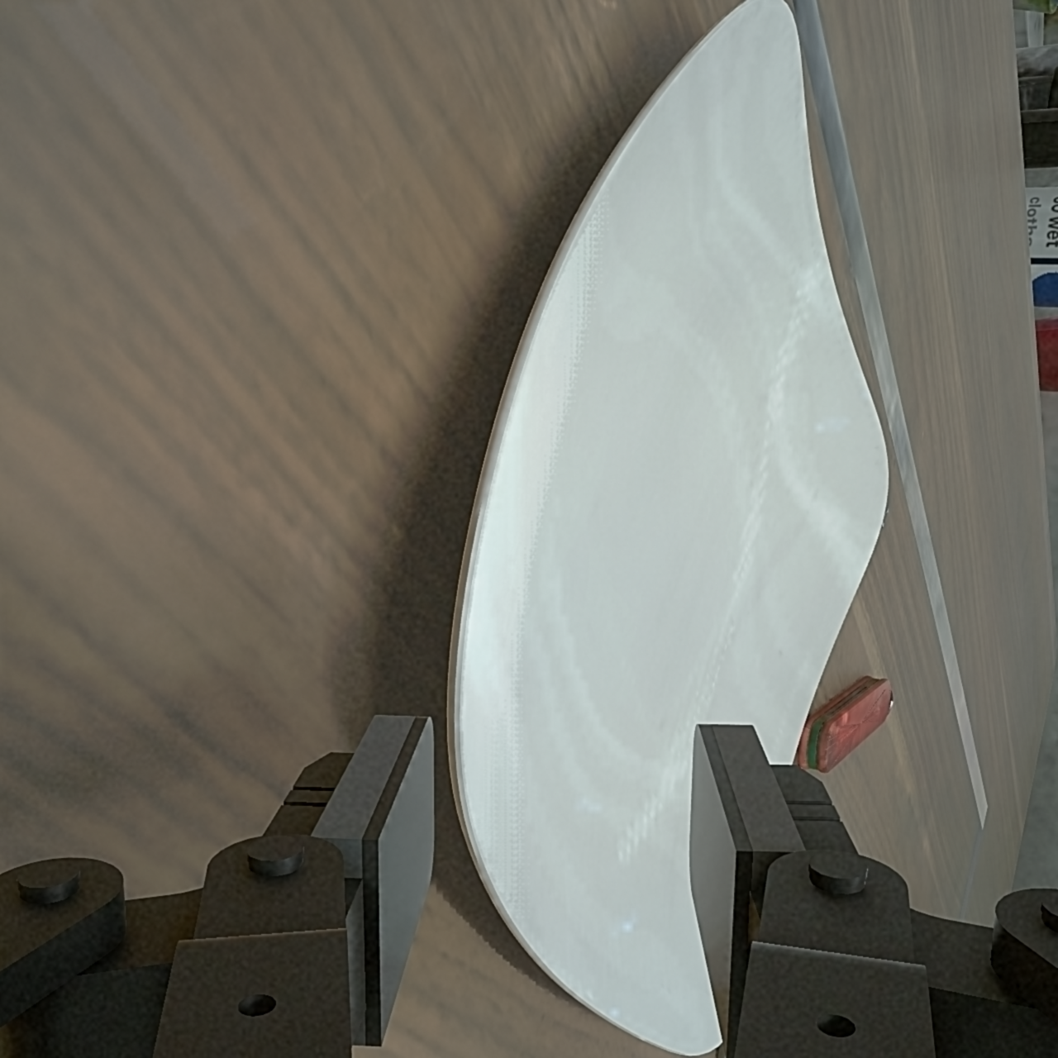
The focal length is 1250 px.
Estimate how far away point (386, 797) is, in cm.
12.8
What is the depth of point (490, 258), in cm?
23.4
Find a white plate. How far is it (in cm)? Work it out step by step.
Position in the image: (582, 690)
Edge pixels: (536, 963), (804, 96)
Apparent size = sqrt((804 - 536)^2 + (963 - 96)^2) = 907 px
Actual size: about 21.4 cm
Distance = focal length * actual size / apparent size = 1250 * 21.4 / 907 = 29.5 cm
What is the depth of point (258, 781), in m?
0.194
